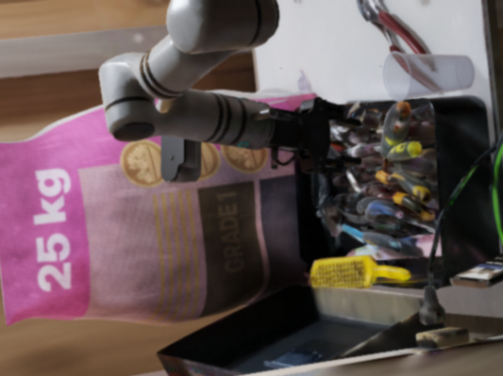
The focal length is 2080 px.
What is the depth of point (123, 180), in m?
2.687
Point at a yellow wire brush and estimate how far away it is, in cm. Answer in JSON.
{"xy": [361, 271], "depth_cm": 270.2}
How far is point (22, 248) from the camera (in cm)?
265.3
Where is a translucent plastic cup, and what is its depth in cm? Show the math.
Position in the image: (403, 86)
Endpoints: (383, 76), (474, 76)
Apparent size = 474 - 383 = 91 px
Physical size ≈ 11.3 cm
Distance from the camera = focal length × physical size / apparent size = 2080 × 11.3 / 91 = 258.3 cm
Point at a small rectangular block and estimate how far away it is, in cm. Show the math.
Position in the image: (450, 335)
Endpoints: (416, 342), (468, 333)
Apparent size = √((468 - 416)² + (342 - 333)²) = 53 px
Physical size ≈ 6.4 cm
Distance from the camera = focal length × physical size / apparent size = 2080 × 6.4 / 53 = 251.2 cm
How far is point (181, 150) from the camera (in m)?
2.401
